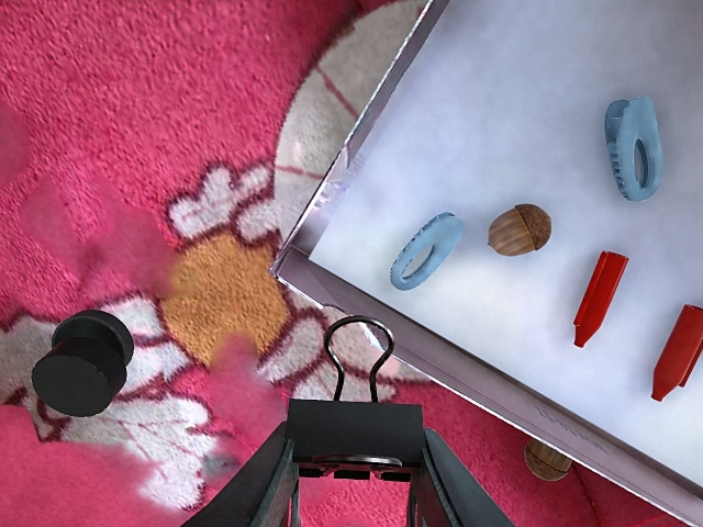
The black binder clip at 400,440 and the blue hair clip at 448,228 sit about 8.9 cm from each other.
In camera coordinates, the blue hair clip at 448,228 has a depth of 15.6 cm.
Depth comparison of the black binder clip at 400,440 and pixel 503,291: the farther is pixel 503,291.
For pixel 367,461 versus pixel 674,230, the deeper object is pixel 674,230.
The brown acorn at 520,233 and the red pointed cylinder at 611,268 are 4.3 cm apart.
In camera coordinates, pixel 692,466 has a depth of 19.5 cm.
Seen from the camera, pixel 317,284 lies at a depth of 15.8 cm.
